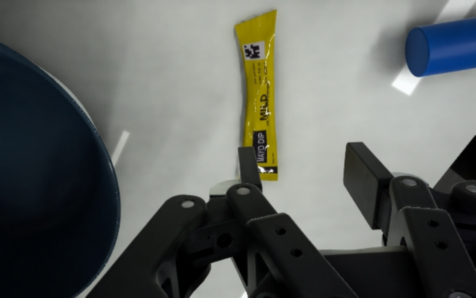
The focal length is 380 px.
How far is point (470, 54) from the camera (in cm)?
21.6
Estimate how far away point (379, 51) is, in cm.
24.2
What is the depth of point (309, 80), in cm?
24.7
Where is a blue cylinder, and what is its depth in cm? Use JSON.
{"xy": [454, 52], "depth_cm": 21.4}
